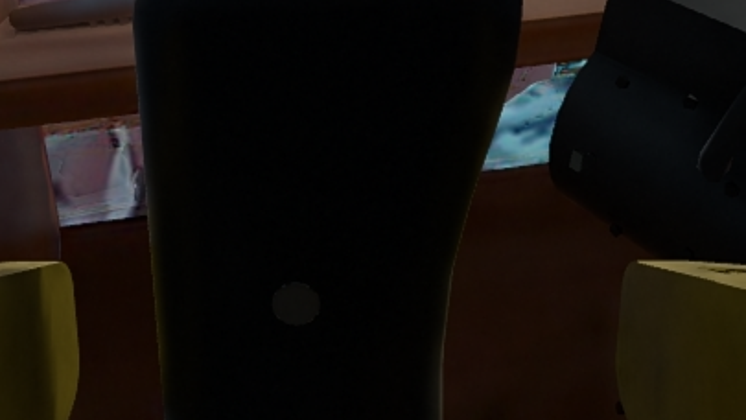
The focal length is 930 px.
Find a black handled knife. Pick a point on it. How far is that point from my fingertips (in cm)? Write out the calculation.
Where the fingertips would meet: at (347, 320), depth ≈ 9.6 cm
Black handled knife: at (358, 113), depth ≈ 7.6 cm
Ahead = object depth - fingertip depth = 7.6 - 9.6 = -2.0 cm
Right of the fingertips ≈ 0.1 cm
Down from the fingertips ≈ -2.2 cm
Straight-line distance = sqrt(ahead^2 + right^2 + down^2) = sqrt((-2.0)^2 + 0.1^2 + (-2.2)^2) = 3.0 cm
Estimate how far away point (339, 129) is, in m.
0.076
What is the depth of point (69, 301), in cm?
9.4
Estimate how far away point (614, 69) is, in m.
0.229
